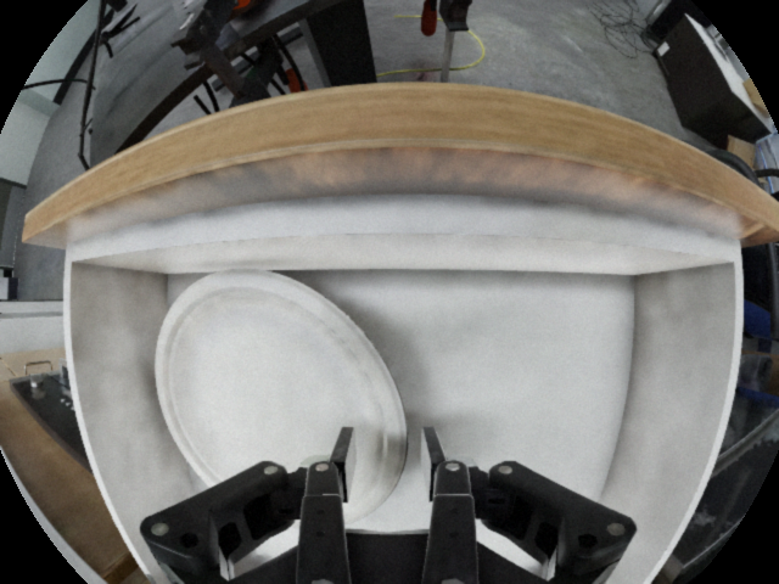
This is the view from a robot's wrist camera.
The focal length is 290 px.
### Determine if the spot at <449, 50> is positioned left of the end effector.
No

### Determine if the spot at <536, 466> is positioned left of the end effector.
No

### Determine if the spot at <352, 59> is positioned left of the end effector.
Yes

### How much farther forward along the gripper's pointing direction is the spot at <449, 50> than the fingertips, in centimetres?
10.6 centimetres

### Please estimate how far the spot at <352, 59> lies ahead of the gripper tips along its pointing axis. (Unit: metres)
0.168 metres

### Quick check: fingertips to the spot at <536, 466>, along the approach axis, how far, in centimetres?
3.1 centimetres

